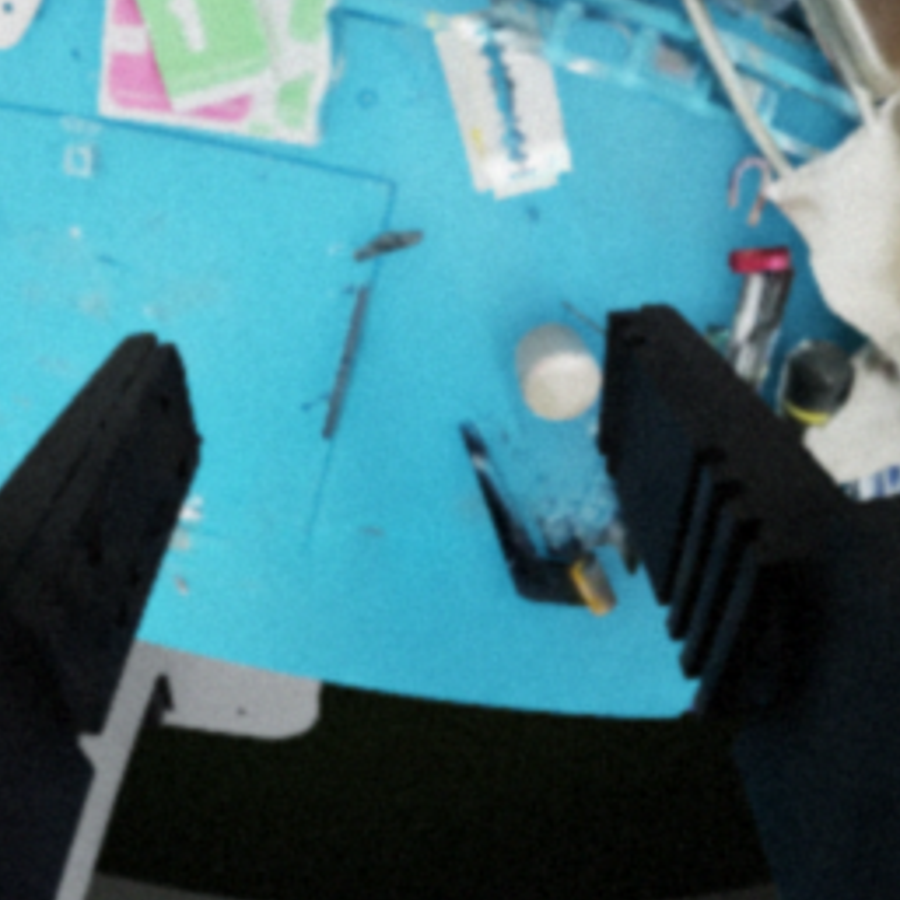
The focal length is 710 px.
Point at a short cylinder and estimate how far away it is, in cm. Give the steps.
Pixel: (551, 348)
Edge pixels: (533, 329), (576, 416)
Size in pixels = √((576 − 533)² + (416 − 329)²) = 97 px
Physical size ≈ 2.3 cm
Distance = focal length × physical size ÷ size in pixels = 710 × 2.3 ÷ 97 = 16.8 cm
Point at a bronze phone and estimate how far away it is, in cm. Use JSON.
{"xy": [894, 43], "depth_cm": 11.0}
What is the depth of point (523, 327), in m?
0.169
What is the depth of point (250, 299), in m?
0.168
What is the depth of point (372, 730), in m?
1.403
